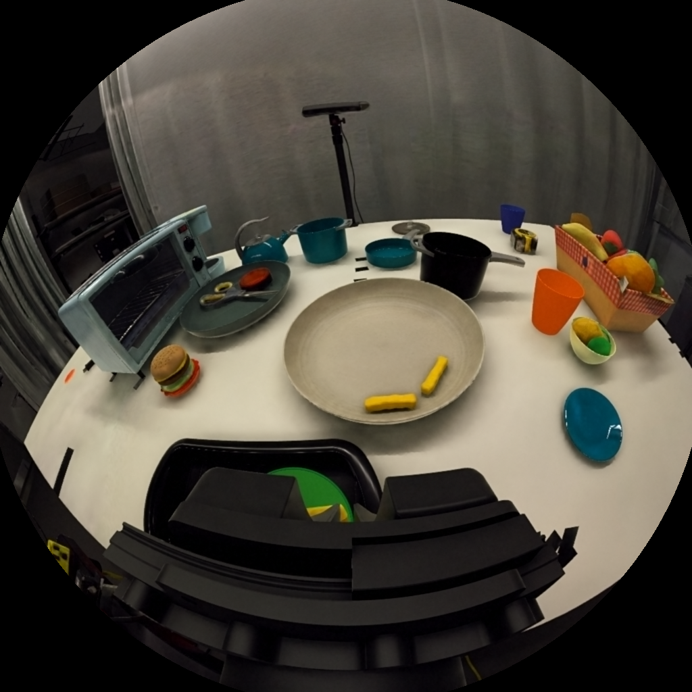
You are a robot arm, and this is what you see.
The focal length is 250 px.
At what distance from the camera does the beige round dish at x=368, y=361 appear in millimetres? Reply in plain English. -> The beige round dish at x=368, y=361 sits about 304 mm away.
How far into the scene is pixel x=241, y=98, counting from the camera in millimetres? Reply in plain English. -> Its depth is about 575 mm.
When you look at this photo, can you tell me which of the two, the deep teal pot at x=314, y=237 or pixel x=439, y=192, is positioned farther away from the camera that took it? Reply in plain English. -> Farther: pixel x=439, y=192
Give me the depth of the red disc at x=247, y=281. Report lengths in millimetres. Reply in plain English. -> Depth: 492 mm.
